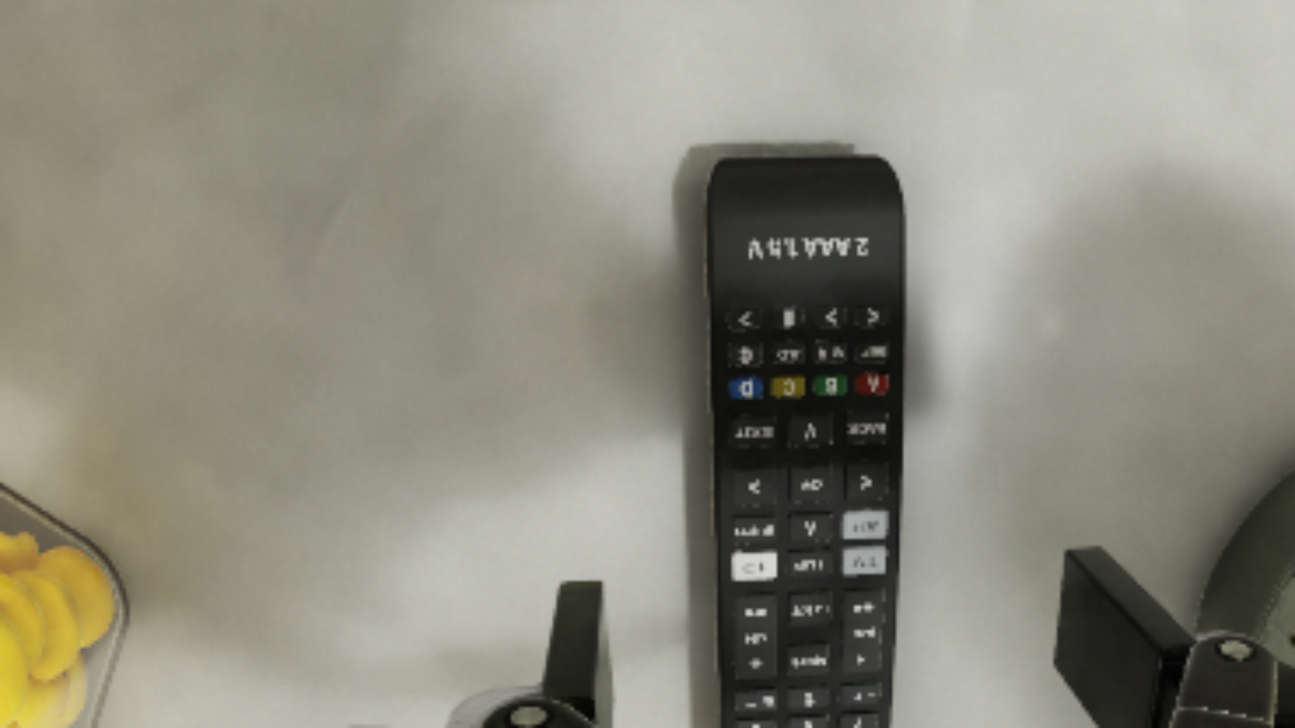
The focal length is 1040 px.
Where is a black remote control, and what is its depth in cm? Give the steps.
Location: (778, 698)
Edges: (714, 500), (902, 500)
Span in pixels = 902 - 714 = 188 px
Actual span: about 4.1 cm
Distance from the camera = focal length * actual span / span in pixels = 1040 * 4.1 / 188 = 22.7 cm
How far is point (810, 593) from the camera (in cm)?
22.8
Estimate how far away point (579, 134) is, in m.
0.222
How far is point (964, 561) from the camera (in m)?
0.252
